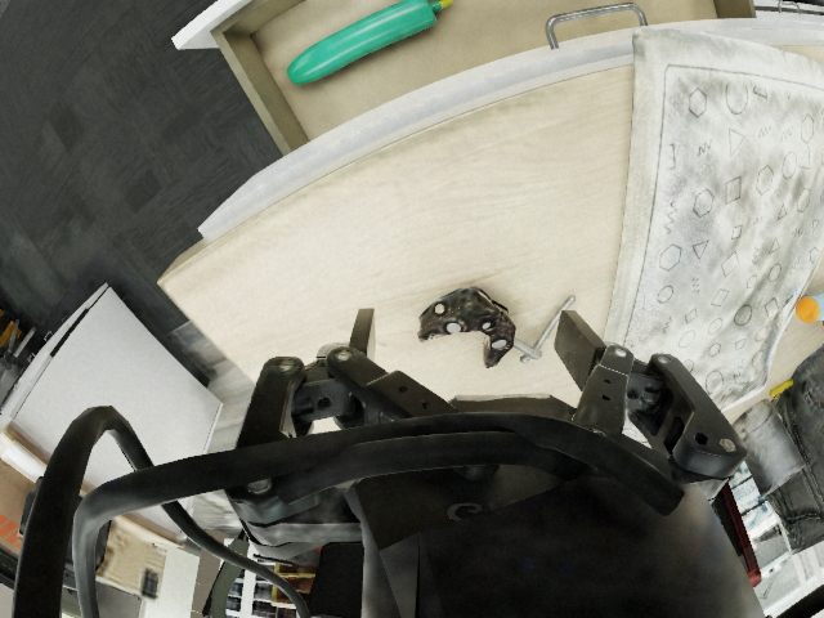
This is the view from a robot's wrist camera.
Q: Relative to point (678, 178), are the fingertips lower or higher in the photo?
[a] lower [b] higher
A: a
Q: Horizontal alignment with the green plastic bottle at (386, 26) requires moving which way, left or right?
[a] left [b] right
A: a
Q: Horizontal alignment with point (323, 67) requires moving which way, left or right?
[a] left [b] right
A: a
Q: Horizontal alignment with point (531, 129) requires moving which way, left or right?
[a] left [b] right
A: b
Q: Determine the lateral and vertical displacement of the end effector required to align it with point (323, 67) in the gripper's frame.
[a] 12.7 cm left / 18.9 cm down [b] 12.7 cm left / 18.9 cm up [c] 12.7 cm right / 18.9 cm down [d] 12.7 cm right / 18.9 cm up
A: b
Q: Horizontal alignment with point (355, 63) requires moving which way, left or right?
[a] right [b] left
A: b
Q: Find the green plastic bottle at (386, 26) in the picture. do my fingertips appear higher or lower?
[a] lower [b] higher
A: a
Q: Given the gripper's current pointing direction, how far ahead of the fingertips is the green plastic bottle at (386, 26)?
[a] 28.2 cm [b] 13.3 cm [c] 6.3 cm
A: a
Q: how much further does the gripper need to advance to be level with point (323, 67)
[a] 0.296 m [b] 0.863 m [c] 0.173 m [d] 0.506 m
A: a
